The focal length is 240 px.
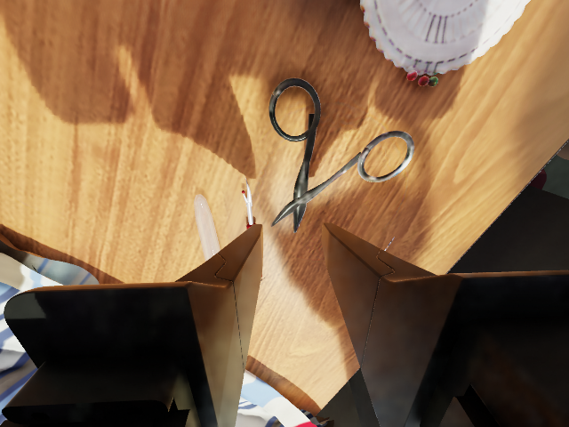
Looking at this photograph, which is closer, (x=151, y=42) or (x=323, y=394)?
(x=151, y=42)

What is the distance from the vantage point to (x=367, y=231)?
0.494 feet

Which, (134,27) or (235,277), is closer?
(235,277)

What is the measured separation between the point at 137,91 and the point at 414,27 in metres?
0.127

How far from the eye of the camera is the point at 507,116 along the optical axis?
0.123 meters

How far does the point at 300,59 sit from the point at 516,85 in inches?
4.27

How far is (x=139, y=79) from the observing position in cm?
10.8

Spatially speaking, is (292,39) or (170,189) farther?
(170,189)

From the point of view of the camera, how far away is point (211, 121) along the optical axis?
117 mm

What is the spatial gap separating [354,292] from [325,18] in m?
0.112

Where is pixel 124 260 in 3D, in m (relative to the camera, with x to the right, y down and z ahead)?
(-0.102, 0.030, 0.151)

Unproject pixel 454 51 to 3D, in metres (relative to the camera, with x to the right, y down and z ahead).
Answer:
(0.076, -0.073, 0.106)

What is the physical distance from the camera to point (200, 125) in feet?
0.386

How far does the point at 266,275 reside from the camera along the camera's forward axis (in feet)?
0.532

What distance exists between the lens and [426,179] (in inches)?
5.38

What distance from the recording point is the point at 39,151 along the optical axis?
0.119m

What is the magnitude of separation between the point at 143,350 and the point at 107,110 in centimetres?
11.8
